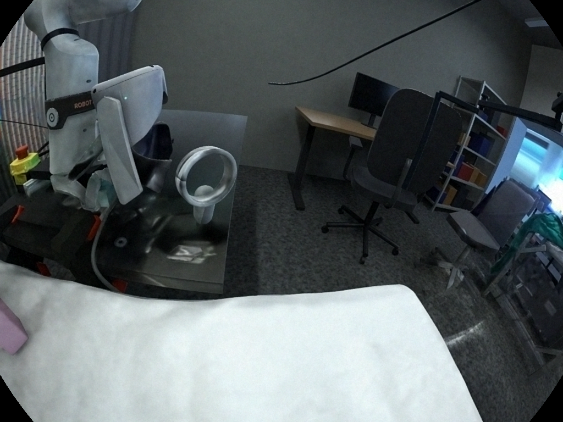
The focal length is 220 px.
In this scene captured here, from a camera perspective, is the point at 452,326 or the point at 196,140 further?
the point at 452,326

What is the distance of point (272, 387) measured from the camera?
0.12 m

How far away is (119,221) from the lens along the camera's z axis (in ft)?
1.03

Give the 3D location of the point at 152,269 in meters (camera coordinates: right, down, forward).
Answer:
(-0.172, 0.078, 0.259)

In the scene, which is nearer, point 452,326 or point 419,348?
point 419,348

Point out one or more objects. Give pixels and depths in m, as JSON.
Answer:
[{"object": "chair", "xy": [471, 236], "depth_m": 1.055}, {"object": "controller", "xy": [199, 200], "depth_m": 0.260}]

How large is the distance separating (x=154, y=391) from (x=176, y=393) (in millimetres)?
15

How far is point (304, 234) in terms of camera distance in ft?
5.16

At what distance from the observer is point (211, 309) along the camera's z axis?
159 millimetres

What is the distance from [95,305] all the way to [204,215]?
0.20m

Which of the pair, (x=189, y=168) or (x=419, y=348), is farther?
(x=189, y=168)

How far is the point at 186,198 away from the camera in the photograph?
0.24 meters

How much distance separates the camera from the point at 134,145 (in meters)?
0.27

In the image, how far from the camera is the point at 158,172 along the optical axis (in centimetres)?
24.1

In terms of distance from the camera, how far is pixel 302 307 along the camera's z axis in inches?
6.98

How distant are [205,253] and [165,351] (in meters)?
0.20

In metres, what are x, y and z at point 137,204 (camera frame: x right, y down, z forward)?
(-0.271, -0.013, 0.361)

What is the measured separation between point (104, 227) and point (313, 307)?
0.34 meters
